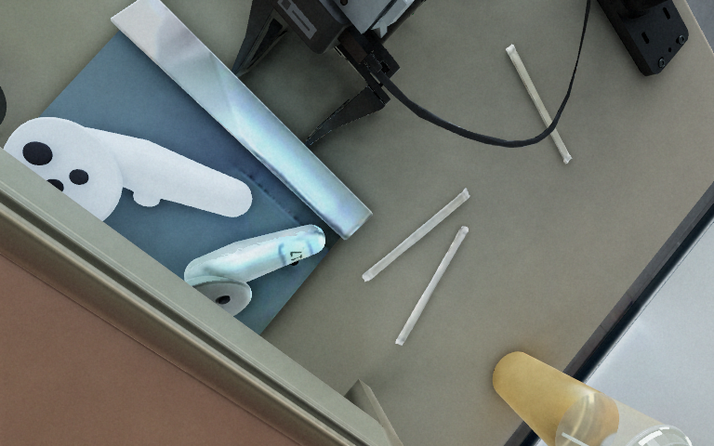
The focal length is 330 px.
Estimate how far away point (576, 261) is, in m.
0.407
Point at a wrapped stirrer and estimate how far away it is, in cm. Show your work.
Position in the image: (370, 271)
Edge pixels: (364, 279), (467, 192)
Span in the image = sqrt((467 - 364)**2 + (279 - 192)**2) = 135 px
Physical span ~ 14.4 cm
Depth = focal length * physical span / span in the image = 330 * 14.4 / 135 = 35.2 cm
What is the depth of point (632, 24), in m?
0.369
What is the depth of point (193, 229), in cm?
28.4
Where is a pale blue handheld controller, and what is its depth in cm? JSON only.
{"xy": [225, 290], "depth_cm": 26.1}
